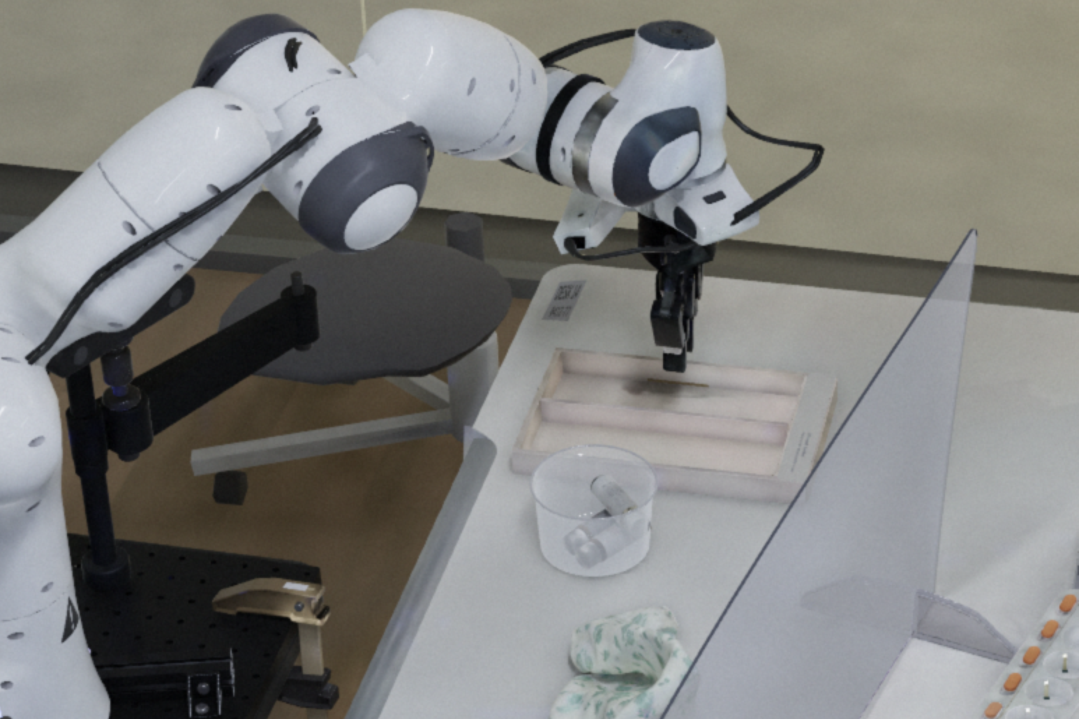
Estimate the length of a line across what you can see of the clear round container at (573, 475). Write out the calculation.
Real span ≈ 10.4 cm
Opposite edges: (536, 510), (651, 510)
Apparent span = 651 - 536 = 115 px
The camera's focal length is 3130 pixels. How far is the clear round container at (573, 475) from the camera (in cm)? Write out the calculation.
Depth = focal length * real span / apparent span = 3130 * 10.4 / 115 = 283.1 cm
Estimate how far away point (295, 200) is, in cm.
240.6
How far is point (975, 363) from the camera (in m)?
3.08
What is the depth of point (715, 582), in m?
2.81
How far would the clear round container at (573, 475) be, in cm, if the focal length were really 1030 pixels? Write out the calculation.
Depth = focal length * real span / apparent span = 1030 * 10.4 / 115 = 93.1 cm
